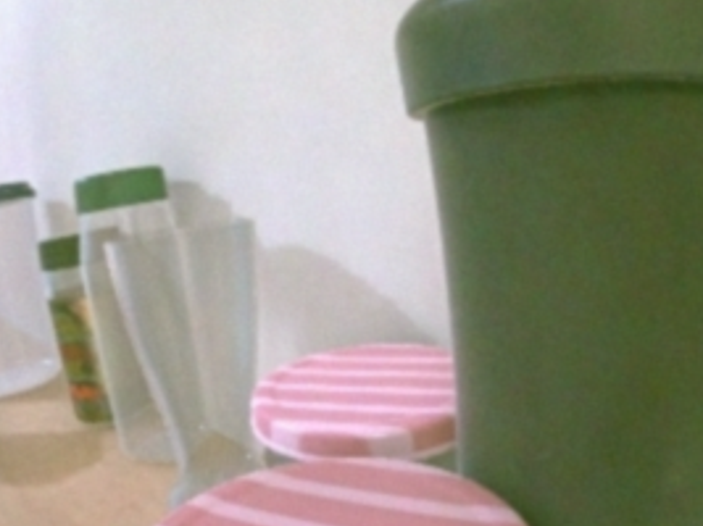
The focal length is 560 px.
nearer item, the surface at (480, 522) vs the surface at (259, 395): surface at (480, 522)
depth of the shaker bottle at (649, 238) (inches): 3.3
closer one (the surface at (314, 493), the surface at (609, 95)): surface at (609, 95)
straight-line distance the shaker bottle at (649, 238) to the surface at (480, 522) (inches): 2.5
